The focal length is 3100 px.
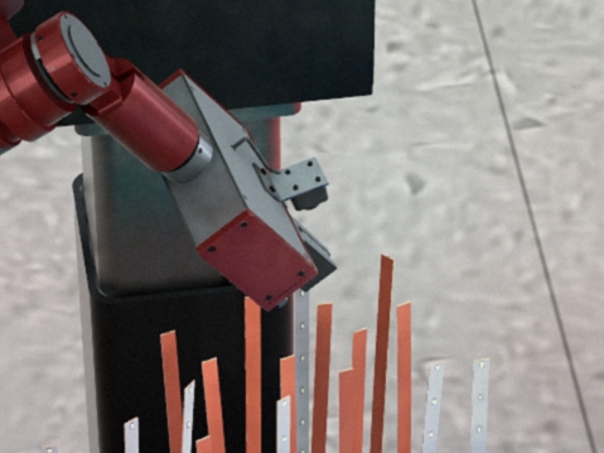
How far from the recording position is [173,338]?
6.832 ft

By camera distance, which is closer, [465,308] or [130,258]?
[130,258]

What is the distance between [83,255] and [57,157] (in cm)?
129.1

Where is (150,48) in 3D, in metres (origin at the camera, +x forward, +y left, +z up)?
(2.291, 0.112, 0.132)

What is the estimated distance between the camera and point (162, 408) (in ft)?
8.365

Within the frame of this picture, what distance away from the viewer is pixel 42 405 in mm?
3468

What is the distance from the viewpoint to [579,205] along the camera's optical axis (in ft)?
12.217

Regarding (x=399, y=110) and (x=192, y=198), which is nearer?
(x=192, y=198)

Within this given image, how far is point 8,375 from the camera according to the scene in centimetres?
350.4

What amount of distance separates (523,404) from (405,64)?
61.7cm

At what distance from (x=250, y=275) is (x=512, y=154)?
1820 mm

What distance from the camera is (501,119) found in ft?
12.611

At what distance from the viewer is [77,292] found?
11.834ft

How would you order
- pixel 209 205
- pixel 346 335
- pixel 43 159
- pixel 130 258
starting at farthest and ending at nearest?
pixel 43 159
pixel 346 335
pixel 130 258
pixel 209 205

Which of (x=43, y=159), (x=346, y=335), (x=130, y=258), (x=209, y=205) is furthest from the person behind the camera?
(x=43, y=159)

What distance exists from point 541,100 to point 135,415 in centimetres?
142.6

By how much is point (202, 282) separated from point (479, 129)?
1396 millimetres

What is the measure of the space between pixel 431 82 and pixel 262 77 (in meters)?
1.584

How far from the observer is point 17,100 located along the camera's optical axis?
191.2 centimetres

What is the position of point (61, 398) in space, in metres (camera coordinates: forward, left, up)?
(3.477, 0.270, -0.192)

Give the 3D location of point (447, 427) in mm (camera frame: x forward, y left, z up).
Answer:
(3444, -161, -223)

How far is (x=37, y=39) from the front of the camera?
190.9 cm

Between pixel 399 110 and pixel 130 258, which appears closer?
pixel 130 258
